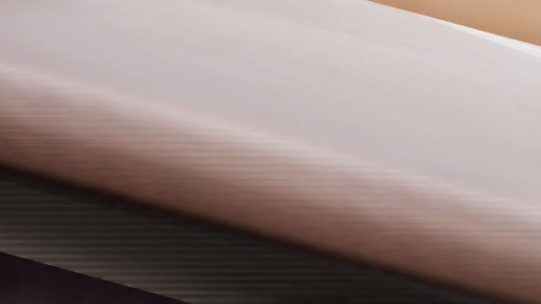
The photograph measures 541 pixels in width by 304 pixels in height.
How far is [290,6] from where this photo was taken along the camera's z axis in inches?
3.79

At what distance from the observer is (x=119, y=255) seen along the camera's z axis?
36 millimetres

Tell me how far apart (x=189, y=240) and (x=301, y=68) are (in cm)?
2.1

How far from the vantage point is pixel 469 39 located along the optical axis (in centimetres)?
12.3

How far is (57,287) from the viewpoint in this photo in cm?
15.4

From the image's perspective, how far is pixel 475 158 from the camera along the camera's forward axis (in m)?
0.041

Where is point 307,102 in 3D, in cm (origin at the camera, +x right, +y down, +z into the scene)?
(0.2, -0.2, 4.3)

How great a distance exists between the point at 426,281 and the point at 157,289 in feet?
0.036

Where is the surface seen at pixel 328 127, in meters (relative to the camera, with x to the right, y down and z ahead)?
(0.003, -0.001, 0.039)

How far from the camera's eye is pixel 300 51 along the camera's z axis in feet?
0.202

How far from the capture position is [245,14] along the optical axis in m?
0.075

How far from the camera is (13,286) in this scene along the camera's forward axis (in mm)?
154

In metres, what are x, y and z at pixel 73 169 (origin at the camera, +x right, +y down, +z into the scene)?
(-0.008, 0.001, 0.035)

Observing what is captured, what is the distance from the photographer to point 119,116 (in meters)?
0.034
